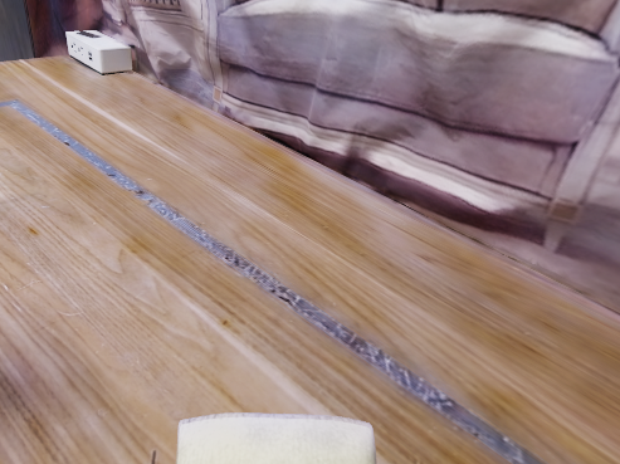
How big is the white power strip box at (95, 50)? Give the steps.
Actual size ≈ 15.2 cm
Endpoints: (66, 36), (131, 69)
Size in pixels = √((131 − 66)² + (69 − 36)²) = 73 px
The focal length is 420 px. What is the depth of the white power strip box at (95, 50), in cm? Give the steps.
Distance = focal length × actual size / size in pixels = 420 × 15.2 / 73 = 87.5 cm
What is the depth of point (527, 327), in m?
0.420
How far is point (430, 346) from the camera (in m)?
0.387
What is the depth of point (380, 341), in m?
0.385
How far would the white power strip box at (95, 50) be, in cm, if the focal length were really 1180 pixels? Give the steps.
Distance = focal length × actual size / size in pixels = 1180 × 15.2 / 73 = 245.7 cm
